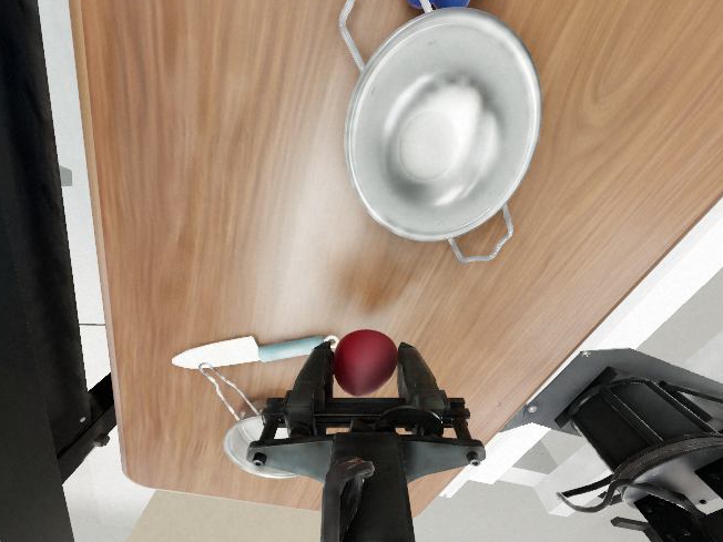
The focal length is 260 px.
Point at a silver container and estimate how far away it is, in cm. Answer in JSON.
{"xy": [418, 131], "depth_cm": 15.6}
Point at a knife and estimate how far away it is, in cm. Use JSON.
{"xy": [226, 356], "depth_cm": 22.9}
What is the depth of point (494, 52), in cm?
12.3
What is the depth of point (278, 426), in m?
0.128
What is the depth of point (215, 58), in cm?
13.9
